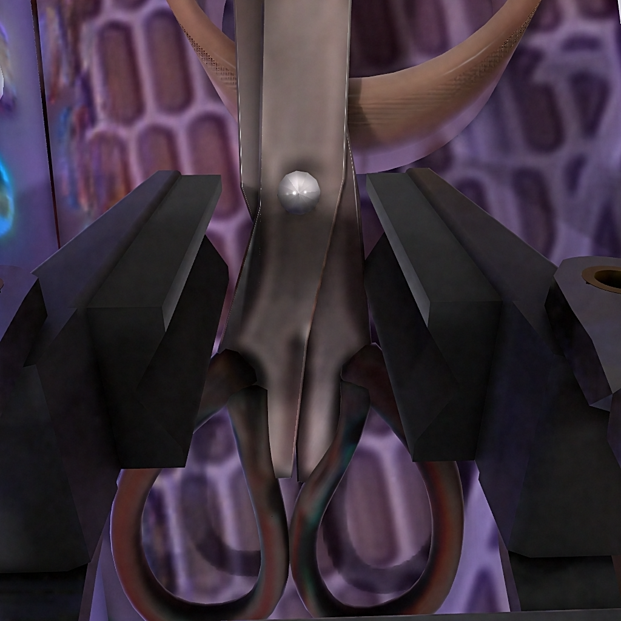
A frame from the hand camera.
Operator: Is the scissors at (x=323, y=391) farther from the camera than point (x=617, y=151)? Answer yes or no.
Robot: No
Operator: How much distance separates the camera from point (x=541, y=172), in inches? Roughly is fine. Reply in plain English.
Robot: Seen from the camera, point (x=541, y=172) lies at a depth of 6 inches.
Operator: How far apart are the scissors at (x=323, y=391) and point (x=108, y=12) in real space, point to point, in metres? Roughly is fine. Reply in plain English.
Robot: A string stretched from the scissors at (x=323, y=391) to point (x=108, y=12) would measure 0.13 metres.
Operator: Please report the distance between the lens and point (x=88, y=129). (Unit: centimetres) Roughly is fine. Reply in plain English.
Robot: Measured from the camera, point (x=88, y=129) is 16 centimetres away.
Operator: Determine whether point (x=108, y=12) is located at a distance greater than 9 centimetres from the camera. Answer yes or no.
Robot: Yes
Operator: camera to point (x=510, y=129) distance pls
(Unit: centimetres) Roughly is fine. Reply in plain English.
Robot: From the viewpoint of this photo, point (x=510, y=129) is 15 centimetres away.
